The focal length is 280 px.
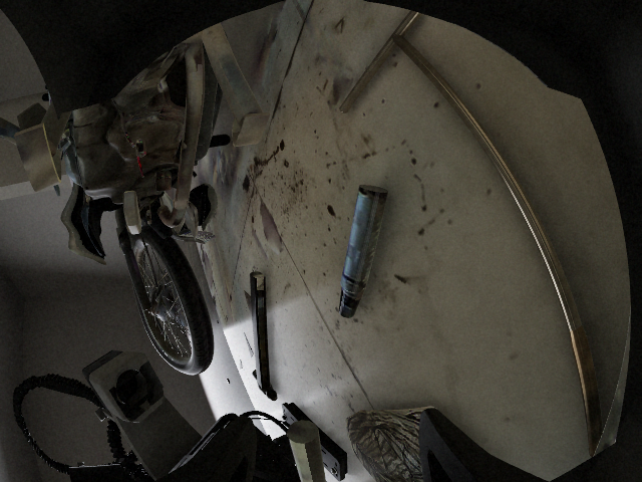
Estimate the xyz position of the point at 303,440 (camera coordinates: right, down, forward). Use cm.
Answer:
(-0.5, 5.6, 6.5)

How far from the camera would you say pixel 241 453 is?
0.223 ft

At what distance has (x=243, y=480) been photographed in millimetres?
66

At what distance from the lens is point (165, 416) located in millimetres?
127

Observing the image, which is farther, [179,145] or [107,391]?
[179,145]

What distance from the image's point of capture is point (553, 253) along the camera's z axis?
0.413 ft

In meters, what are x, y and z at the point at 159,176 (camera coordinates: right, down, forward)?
(-0.282, -0.113, 0.428)

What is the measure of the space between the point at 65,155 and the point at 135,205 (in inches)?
6.81

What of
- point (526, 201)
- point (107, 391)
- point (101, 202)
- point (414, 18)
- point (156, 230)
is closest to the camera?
point (107, 391)

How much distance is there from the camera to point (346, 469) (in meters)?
0.374

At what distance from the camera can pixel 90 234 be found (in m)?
0.416

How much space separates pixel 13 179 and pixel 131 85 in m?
1.603

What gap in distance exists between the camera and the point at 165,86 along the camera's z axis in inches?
12.39

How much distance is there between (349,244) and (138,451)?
0.233 metres

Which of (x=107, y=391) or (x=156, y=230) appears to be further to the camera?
(x=156, y=230)

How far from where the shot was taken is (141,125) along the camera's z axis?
33.1cm

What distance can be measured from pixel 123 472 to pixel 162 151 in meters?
0.427
